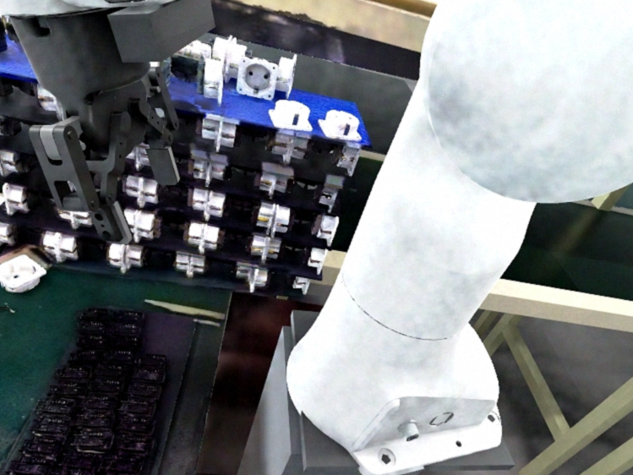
nearest pick (the spot at x=614, y=137, the dark tray located at x=160, y=334): The spot at x=614, y=137.
more remote of the spot at x=456, y=41 and the white socket block located at x=346, y=120: The white socket block located at x=346, y=120.
depth to the pale stick located at x=174, y=307: 571 mm.
less depth (the spot at x=541, y=466 vs the spot at x=270, y=241): The spot at x=270, y=241.
measured distance the dark tray located at x=160, y=334 to the spot at x=541, y=466: 1283 mm.
